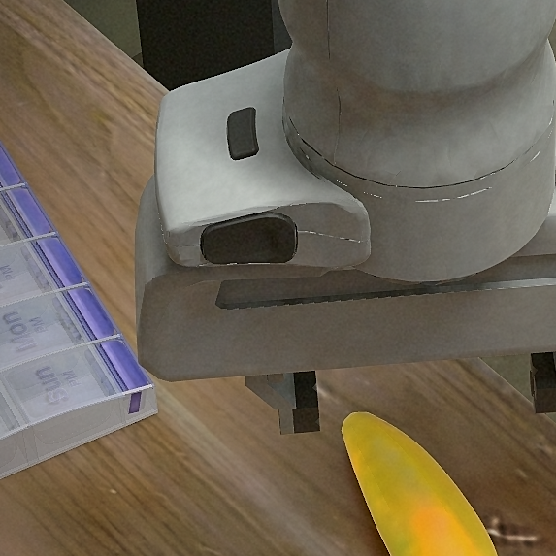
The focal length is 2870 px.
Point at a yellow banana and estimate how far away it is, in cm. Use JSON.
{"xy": [375, 448], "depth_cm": 113.7}
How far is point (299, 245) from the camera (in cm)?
92.2
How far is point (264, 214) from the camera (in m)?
0.911
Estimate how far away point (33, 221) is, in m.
1.225
